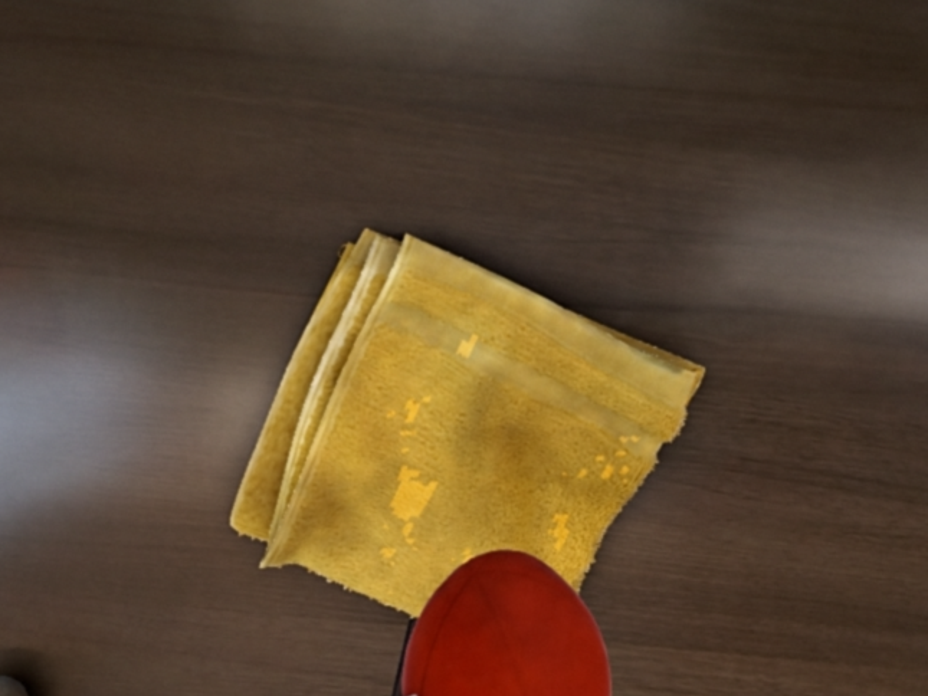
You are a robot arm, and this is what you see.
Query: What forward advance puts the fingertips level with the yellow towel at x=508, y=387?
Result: 5.7 cm
